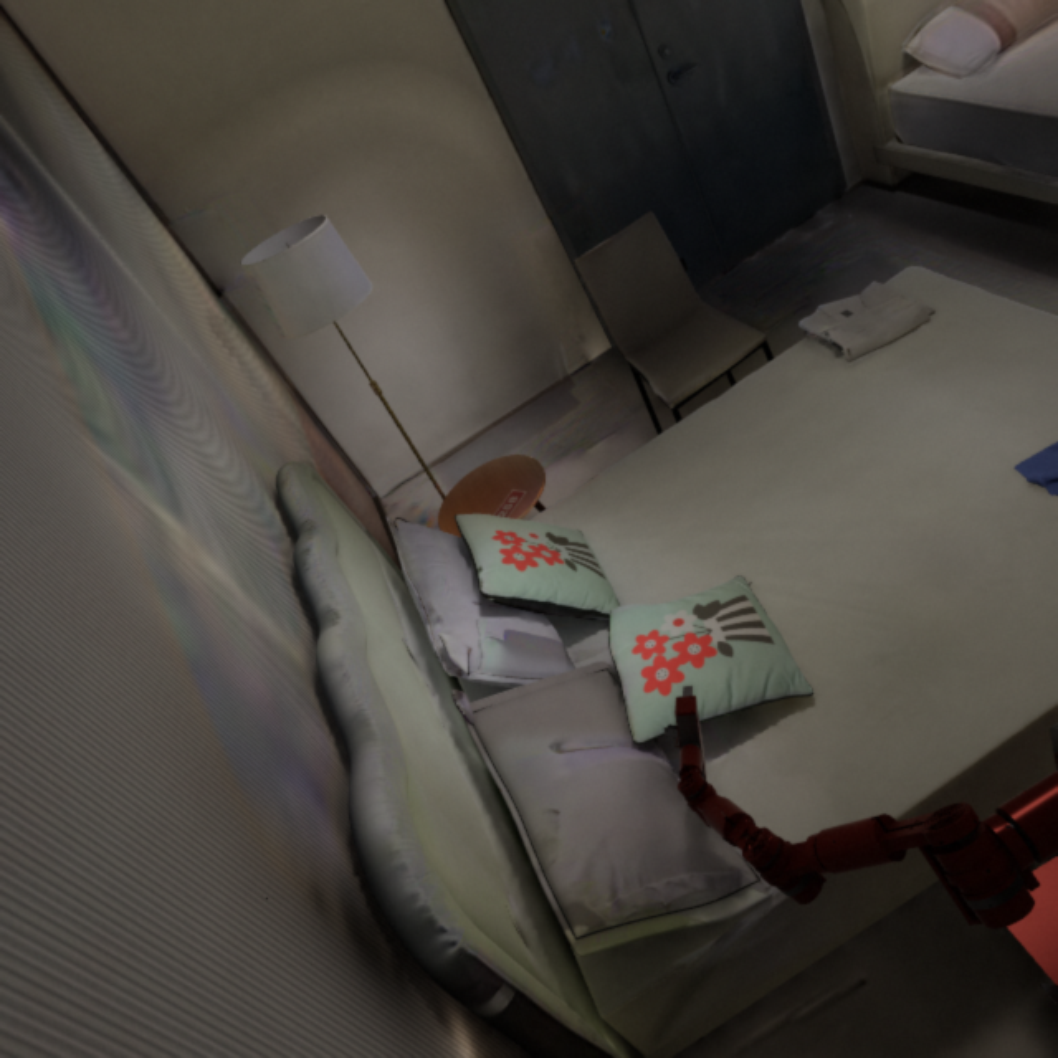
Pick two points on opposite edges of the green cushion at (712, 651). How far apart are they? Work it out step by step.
Real size: about 39.1 cm
Opposite edges: (618, 678), (780, 632)
Size in pixels = sqrt((780 - 618)^2 + (678 - 632)^2) = 168 px
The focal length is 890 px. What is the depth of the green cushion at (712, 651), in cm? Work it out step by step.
Depth = focal length * real size / size in pixels = 890 * 39.1 / 168 = 207.1 cm
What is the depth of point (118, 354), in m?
1.926
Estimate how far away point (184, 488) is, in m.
1.787
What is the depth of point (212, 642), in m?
1.438
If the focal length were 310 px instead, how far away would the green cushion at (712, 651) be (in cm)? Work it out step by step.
Depth = focal length * real size / size in pixels = 310 * 39.1 / 168 = 72.1 cm
